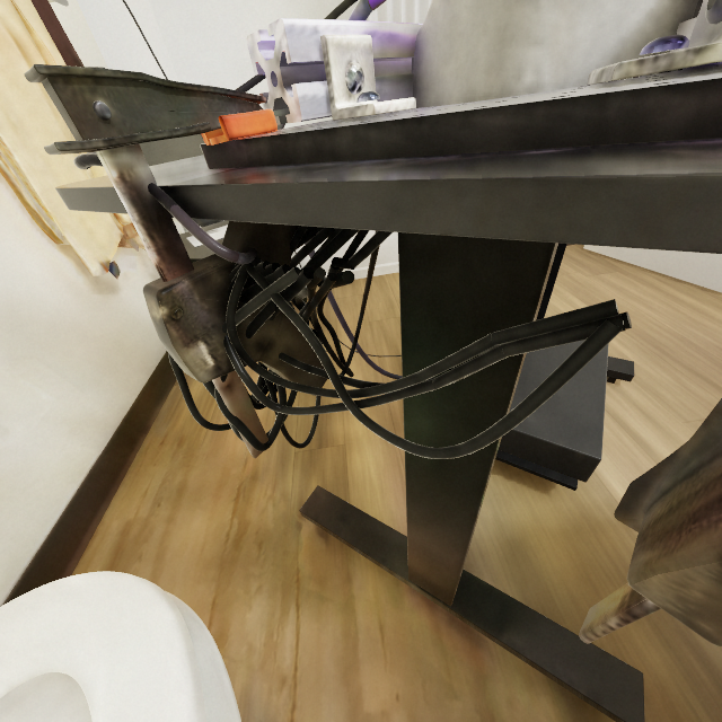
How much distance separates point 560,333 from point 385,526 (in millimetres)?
658

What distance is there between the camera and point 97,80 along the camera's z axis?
4.88 inches

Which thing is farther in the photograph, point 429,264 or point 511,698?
point 511,698

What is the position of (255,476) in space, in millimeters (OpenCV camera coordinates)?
(-296, 325, 877)

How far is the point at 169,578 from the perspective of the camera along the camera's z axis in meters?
0.702

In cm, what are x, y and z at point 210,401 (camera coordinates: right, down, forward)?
(-55.2, 14.7, 114.5)

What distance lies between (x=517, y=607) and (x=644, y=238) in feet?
2.228

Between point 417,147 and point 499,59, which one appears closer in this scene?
point 417,147

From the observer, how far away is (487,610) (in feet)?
1.759

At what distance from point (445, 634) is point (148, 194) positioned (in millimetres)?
762

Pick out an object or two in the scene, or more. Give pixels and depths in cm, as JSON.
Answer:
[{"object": "cord", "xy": [157, 192], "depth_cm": 15.2}, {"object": "black tubes", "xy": [538, 343], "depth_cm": 11.4}]

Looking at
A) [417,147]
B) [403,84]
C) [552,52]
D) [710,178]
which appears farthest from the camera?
[403,84]

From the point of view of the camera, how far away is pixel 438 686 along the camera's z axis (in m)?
0.523

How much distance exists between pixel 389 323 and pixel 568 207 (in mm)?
1332

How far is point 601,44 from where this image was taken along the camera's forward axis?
0.476 feet

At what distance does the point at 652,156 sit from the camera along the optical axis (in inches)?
3.00

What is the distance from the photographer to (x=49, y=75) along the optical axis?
11.2 cm

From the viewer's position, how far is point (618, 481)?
74.3 centimetres
